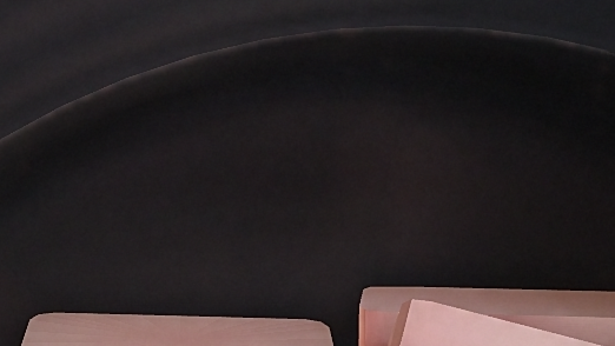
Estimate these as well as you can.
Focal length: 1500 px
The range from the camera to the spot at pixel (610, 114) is 0.18 m.
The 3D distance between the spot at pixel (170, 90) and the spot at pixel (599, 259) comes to 0.06 m.
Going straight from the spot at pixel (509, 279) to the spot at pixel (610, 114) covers 0.03 m.
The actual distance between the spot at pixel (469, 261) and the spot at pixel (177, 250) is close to 0.04 m.
